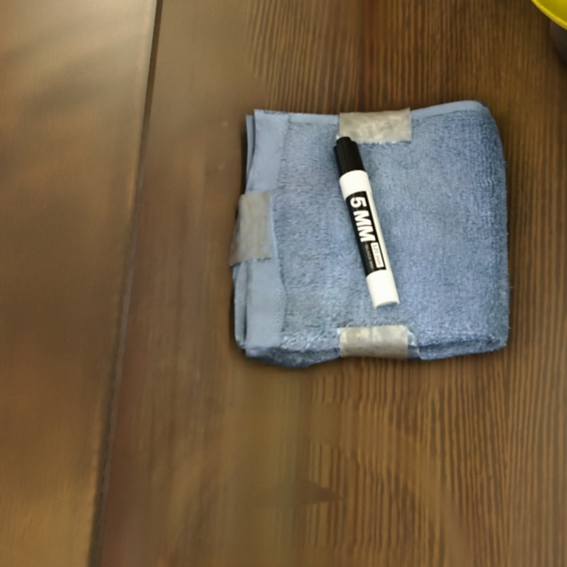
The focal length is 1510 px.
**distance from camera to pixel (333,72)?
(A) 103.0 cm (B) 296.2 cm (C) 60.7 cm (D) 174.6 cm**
A

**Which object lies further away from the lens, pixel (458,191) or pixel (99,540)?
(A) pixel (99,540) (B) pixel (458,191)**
B

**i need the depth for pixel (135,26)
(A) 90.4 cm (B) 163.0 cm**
A

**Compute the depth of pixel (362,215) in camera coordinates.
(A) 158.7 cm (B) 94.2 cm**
B

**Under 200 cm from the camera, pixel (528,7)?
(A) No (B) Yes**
B

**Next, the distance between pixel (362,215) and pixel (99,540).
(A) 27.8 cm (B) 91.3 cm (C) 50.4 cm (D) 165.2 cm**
A

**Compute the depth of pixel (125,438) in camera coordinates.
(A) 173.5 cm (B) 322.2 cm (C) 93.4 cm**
C

